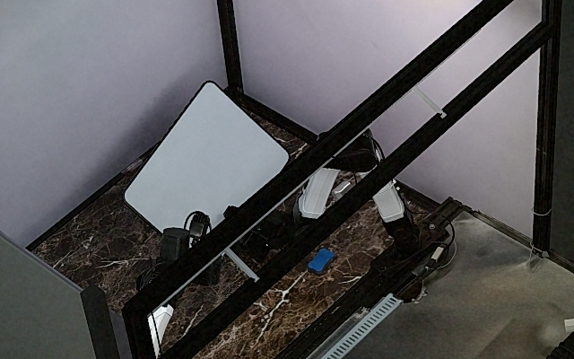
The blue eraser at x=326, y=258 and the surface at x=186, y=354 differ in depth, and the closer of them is the surface at x=186, y=354.
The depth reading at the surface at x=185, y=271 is 295 cm.
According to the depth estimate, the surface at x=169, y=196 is 415 cm from the camera.
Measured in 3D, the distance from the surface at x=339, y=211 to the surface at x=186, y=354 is 43 cm.
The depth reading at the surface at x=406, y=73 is 326 cm.
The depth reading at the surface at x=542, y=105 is 378 cm.
